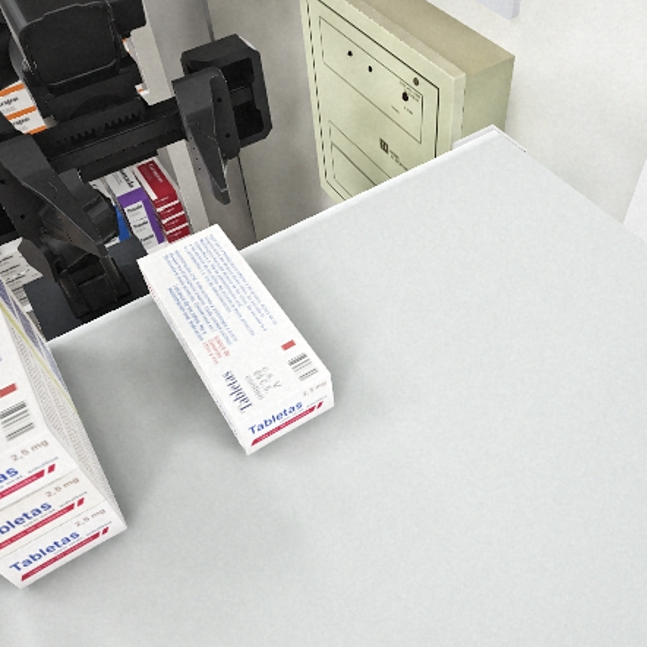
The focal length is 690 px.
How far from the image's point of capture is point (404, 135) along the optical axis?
91.8 cm

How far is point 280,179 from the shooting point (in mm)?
1744

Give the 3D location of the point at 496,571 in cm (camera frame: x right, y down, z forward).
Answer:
(6.3, 9.0, 24.8)

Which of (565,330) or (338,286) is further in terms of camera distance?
(338,286)

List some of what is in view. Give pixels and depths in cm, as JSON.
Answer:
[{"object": "carton", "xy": [259, 340], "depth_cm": 29.1}]

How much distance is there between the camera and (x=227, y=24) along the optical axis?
61.86 inches

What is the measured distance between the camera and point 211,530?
268 mm

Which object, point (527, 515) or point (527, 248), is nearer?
point (527, 515)

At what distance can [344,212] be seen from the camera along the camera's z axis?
1.223 feet

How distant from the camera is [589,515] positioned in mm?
258

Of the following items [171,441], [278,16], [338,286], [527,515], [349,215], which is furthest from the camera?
[278,16]

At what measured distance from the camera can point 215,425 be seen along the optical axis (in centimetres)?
29.7

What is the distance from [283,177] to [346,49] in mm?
781

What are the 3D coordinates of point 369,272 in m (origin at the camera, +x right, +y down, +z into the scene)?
(0.023, -0.025, 0.344)

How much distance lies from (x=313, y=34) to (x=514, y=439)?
0.88 m

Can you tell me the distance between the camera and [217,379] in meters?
0.28

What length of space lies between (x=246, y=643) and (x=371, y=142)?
0.87 metres

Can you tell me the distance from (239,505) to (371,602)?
0.208 feet
